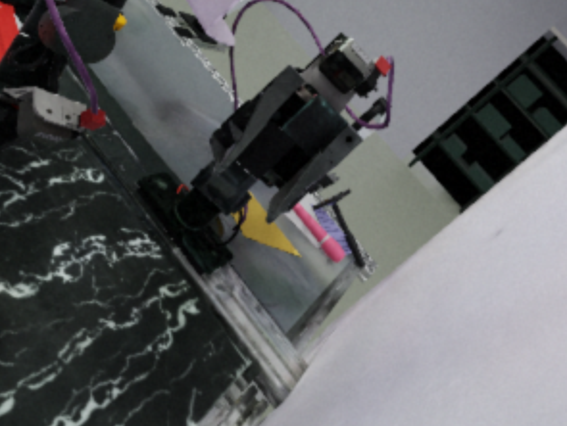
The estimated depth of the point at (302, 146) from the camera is 0.448 m.
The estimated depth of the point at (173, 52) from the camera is 1.268 m.
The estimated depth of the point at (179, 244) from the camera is 0.837 m.
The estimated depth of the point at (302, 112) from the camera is 0.438 m.
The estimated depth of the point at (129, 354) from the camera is 0.662 m.
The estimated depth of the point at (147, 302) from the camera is 0.724 m.
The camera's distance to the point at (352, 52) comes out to 0.411 m.
